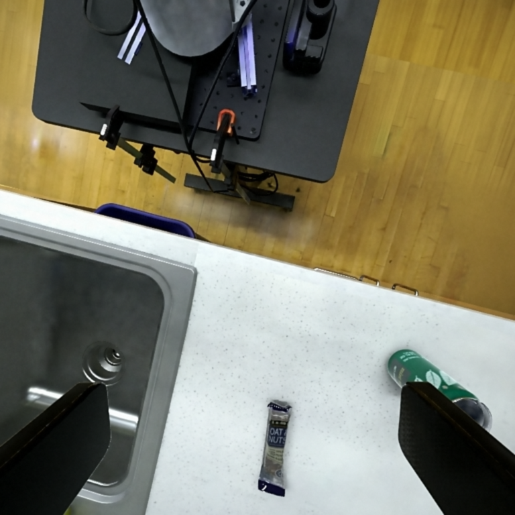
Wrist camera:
[request] Determine if the end effector, advanced 10 cm along its pointing direction, would still be short of the wrapped snack bar seen at (275, 437). (Y/N)
[reply] Y
[request] How far is pixel (202, 262) from where the fingertips are? Round it.
[reply] roughly 28 cm
[request] lateral delta fingertips to the wrapped snack bar seen at (275, 437)
Round it.
[reply] 3 cm right
[request] Distance of pixel (206, 42) from the gripper fingertips? Round it.
[reply] roughly 44 cm
[request] Hey, is pixel (373, 340) within 14 cm of your fingertips right now? (Y/N)
[reply] N
[request] How far above or below the gripper's pointing line is the wrapped snack bar seen at (275, 437) in the wrist camera image? Round it.
[reply] 27 cm down
